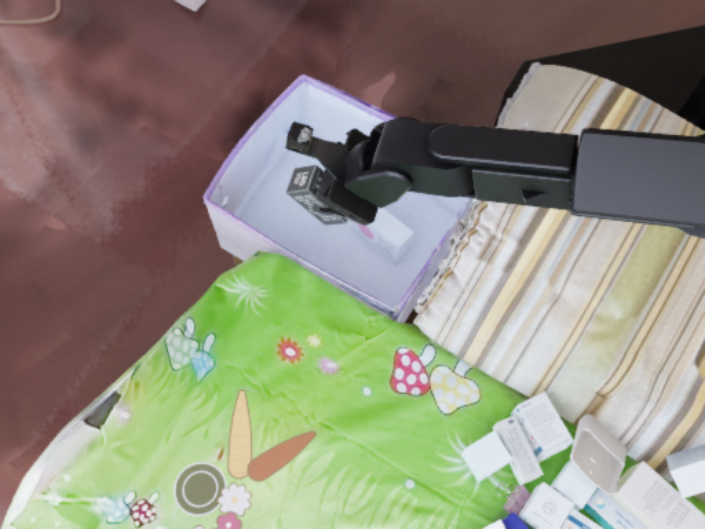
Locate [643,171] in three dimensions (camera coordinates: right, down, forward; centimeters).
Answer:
(27.5, -8.8, 77.6)

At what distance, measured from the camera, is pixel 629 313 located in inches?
37.57

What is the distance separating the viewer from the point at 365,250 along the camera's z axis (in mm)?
1228

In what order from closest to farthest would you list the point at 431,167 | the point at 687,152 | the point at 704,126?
1. the point at 687,152
2. the point at 431,167
3. the point at 704,126

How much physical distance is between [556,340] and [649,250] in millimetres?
155

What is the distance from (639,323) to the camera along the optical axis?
3.130 ft

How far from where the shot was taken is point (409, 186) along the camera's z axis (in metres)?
0.895

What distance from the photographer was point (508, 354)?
0.984m

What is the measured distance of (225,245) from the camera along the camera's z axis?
3.979 ft

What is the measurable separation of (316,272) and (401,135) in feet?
0.833

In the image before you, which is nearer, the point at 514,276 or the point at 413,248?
the point at 514,276

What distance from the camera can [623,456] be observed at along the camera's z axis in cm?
95.1

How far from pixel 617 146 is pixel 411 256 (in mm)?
483

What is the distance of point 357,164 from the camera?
3.026ft

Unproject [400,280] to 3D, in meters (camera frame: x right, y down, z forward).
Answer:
(0.070, 0.023, 1.210)

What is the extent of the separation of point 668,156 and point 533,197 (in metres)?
0.139

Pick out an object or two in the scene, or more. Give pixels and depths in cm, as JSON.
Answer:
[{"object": "long white carton", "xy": [529, 470], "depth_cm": 94.4}, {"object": "light grey holder", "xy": [605, 462], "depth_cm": 95.8}, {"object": "white cube carton", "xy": [485, 459], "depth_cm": 94.2}]

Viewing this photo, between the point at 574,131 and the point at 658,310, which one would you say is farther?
the point at 574,131
